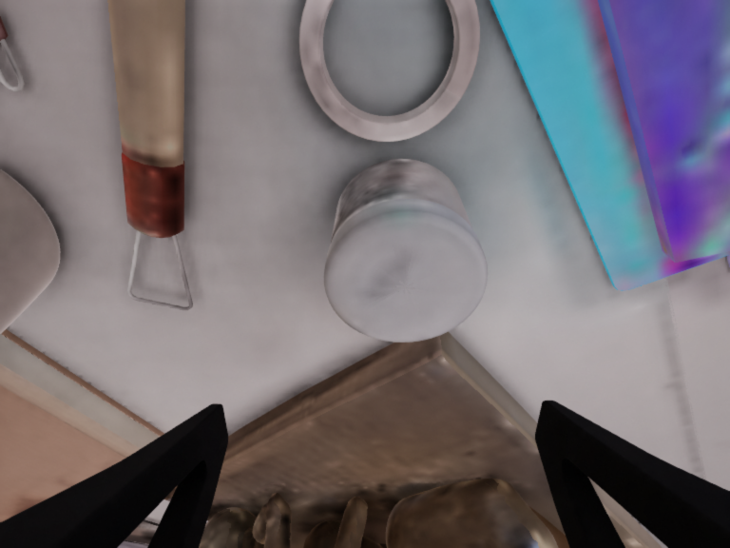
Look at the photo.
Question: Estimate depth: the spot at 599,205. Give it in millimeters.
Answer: roughly 177 millimeters

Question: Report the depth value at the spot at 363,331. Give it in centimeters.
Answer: roughly 15.7 centimeters

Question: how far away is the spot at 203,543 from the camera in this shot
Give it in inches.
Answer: roughly 11.5 inches

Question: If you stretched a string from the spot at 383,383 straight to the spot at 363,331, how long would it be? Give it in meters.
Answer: roughly 0.075 meters

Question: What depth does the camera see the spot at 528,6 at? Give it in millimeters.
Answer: roughly 134 millimeters

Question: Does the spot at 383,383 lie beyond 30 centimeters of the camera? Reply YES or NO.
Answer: NO

